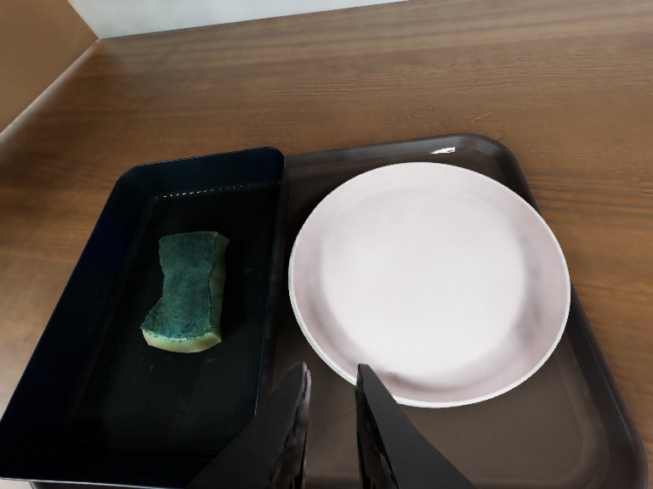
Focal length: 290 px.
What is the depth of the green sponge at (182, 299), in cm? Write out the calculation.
True size ≈ 10.3 cm
Edges: (179, 352), (188, 232)
Size in the image = sqrt((188 - 179)^2 + (352 - 232)^2) = 120 px
Depth = focal length * true size / size in the image = 290 * 10.3 / 120 = 24.9 cm
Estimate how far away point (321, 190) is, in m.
0.301
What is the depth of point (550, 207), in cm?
24.9
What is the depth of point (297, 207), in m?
0.296
